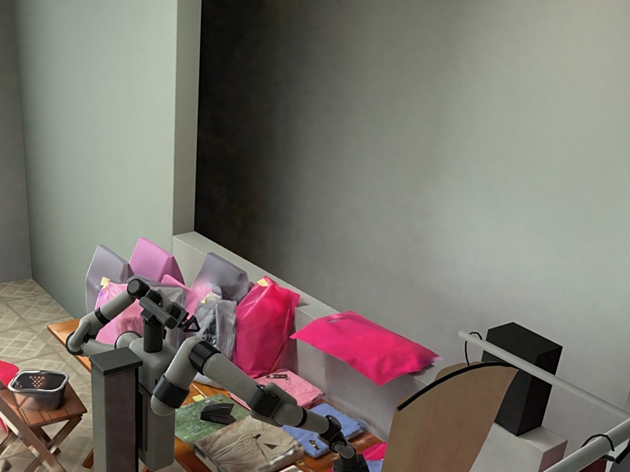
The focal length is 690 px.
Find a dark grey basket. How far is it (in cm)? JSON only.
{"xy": [33, 385], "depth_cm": 319.7}
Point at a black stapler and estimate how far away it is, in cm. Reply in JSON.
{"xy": [220, 417], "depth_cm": 256.0}
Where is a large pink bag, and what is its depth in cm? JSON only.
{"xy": [378, 347], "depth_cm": 254.1}
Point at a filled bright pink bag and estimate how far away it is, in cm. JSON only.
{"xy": [263, 305], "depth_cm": 282.6}
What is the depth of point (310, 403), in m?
2.724
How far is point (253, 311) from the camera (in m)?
2.831
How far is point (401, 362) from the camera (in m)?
2.455
